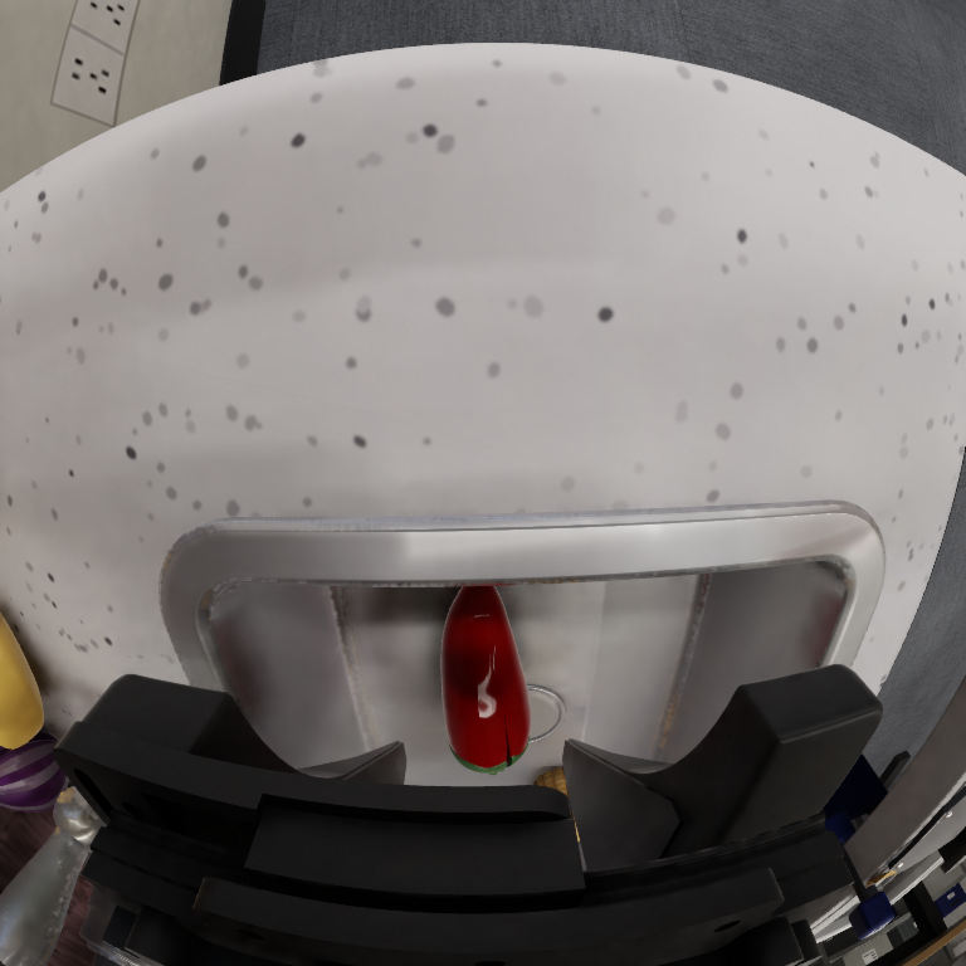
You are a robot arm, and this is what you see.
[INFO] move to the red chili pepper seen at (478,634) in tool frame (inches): 0.1 to the left, 1.6 up, 0.6 forward
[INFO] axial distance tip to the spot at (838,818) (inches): 0.6
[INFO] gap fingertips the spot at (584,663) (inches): 2.2
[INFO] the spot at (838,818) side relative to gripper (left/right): right
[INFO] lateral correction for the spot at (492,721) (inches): 0.1 to the right
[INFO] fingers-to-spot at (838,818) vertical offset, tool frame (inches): 6.8 down
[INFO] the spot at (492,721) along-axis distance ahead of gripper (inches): 0.2
